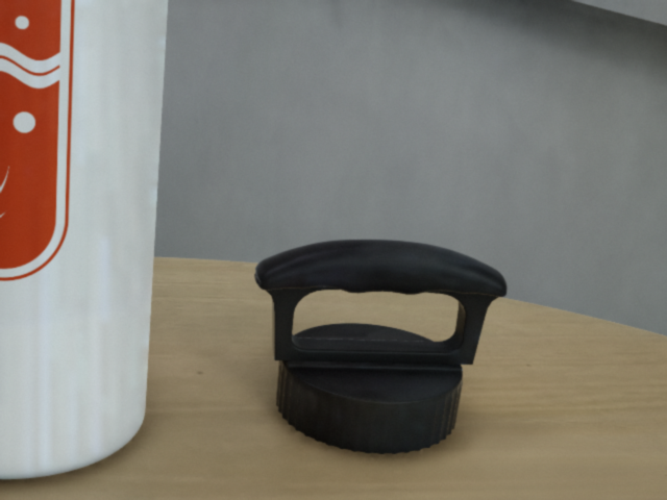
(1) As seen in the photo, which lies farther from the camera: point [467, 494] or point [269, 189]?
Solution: Looks like point [269, 189].
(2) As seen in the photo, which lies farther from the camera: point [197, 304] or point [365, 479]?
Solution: Looks like point [197, 304].
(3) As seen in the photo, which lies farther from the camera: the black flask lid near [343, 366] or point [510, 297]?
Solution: Looks like point [510, 297].
